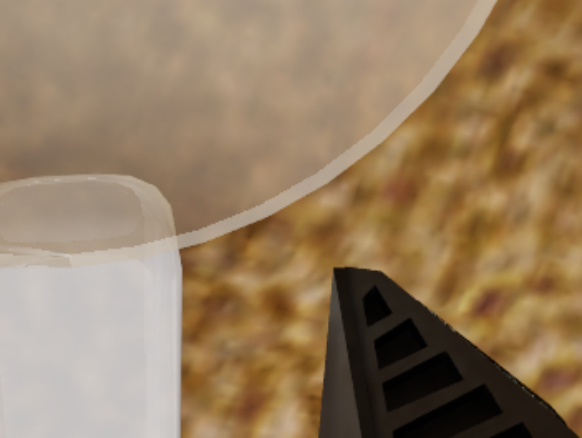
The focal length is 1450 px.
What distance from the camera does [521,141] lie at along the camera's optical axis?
176mm

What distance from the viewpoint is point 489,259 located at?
177 millimetres

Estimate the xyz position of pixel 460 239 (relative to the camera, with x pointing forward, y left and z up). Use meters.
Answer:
(0.174, -0.020, -0.002)

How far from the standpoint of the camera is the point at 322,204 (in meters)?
0.163

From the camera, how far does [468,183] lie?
173 mm

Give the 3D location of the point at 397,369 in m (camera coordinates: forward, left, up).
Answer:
(0.124, -0.009, -0.012)

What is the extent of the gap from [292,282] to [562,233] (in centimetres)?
3.5

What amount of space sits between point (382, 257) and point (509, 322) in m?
0.023

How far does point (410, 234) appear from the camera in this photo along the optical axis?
0.170 metres

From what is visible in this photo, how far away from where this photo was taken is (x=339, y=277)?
5.21 inches

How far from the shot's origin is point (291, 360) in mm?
183

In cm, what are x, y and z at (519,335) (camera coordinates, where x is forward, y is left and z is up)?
(18.6, -2.8, -1.4)

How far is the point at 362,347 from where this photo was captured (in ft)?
0.412

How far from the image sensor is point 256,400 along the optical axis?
18.6cm
